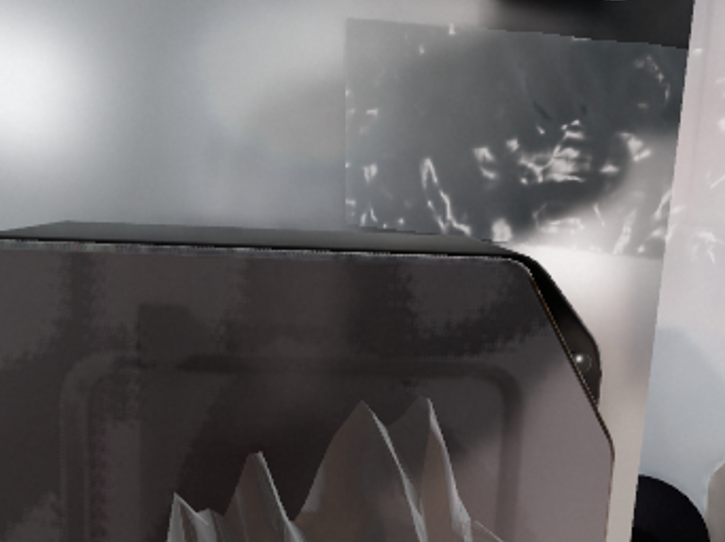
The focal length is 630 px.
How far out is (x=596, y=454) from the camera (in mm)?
293

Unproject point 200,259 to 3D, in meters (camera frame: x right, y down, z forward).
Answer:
(-0.070, -0.004, 0.267)

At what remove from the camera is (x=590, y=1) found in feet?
1.387

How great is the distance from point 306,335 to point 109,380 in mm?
89

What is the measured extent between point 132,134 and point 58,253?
6.49 inches

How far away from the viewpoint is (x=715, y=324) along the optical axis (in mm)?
1314

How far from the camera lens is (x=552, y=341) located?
0.285 meters

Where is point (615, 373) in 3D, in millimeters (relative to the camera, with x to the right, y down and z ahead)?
(177, 74, 451)

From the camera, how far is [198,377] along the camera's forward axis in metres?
0.275

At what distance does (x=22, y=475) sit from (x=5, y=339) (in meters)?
0.061

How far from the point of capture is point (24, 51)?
39.3 cm

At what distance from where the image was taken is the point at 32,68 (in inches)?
15.53

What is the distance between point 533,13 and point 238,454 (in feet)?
1.083

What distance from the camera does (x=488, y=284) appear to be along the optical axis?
280 mm
